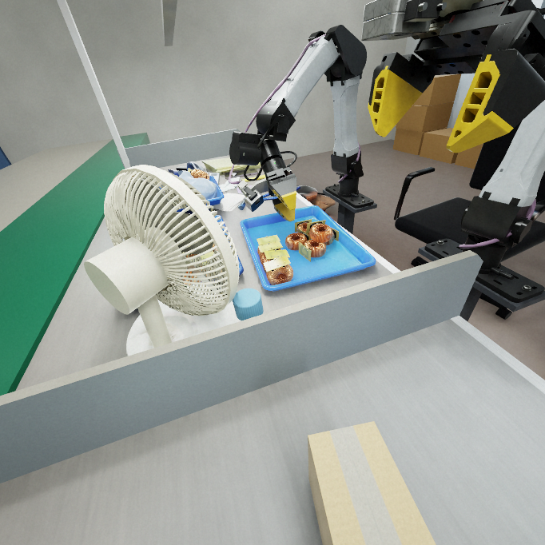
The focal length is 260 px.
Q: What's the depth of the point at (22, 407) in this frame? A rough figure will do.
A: approx. 25 cm
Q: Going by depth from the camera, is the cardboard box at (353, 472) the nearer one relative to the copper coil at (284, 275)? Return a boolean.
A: true
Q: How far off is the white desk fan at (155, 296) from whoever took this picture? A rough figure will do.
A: approx. 36 cm
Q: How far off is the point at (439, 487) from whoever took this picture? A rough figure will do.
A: approx. 28 cm
